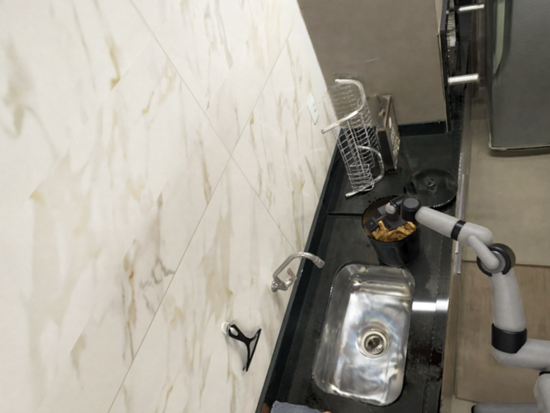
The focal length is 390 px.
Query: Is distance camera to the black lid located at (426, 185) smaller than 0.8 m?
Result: No
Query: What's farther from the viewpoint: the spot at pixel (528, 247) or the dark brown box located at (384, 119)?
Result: spot at pixel (528, 247)
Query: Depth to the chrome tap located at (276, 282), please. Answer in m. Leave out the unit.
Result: 1.42
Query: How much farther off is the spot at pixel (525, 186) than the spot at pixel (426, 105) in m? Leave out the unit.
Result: 0.75
